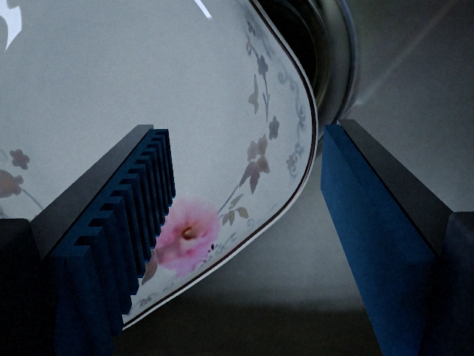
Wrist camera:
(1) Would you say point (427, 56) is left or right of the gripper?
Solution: Pretty sure it's right.
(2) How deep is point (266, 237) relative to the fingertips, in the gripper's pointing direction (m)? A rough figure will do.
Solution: That'd be 0.08 m.
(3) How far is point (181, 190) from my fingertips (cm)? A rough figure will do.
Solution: Around 11 cm to point (181, 190).
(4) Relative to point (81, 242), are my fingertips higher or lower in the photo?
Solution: In the photo, the fingertips appear higher than point (81, 242).
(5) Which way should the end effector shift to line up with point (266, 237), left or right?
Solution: I'm going with right.
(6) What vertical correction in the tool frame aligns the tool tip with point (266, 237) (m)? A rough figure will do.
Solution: Move 0.08 m down.
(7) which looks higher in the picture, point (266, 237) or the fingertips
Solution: The fingertips are higher in the picture.
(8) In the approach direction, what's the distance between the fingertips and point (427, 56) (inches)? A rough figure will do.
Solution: Point (427, 56): 3 in.
